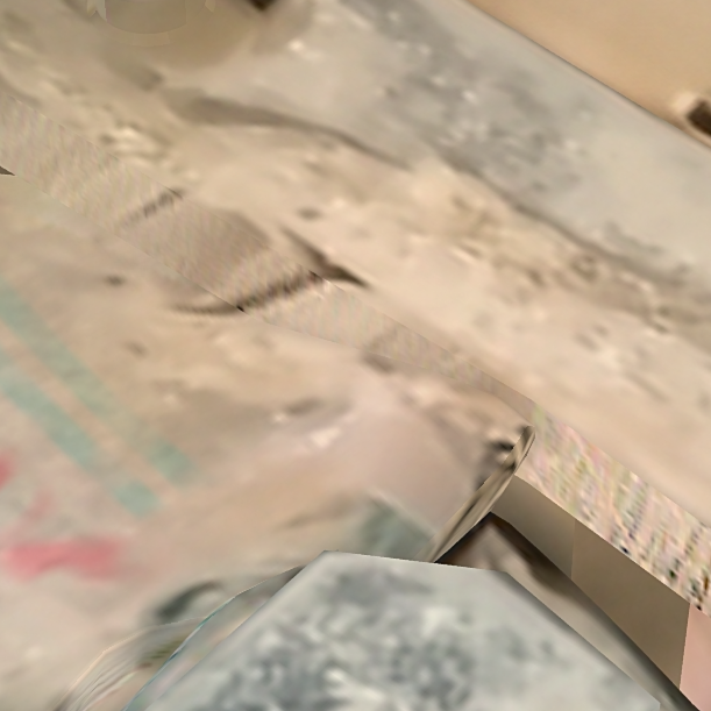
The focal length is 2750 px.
Euclidean distance the surface at <310, 43> to the surface at <148, 27> - 3.7 centimetres.
camera depth of the surface at <384, 661> - 48.9 centimetres.
lens-to-surface at <208, 207> distance - 59.2 centimetres.
estimated depth of the surface at <291, 396> - 58.4 centimetres.
the surface at <148, 27> depth from viewpoint - 62.6 centimetres.
estimated 3D distance, the surface at <635, 506> to the surface at <291, 396> - 8.2 centimetres.
real distance the surface at <208, 207> to the surface at <384, 661> - 13.9 centimetres.
depth at the surface at <310, 43> - 62.8 centimetres.
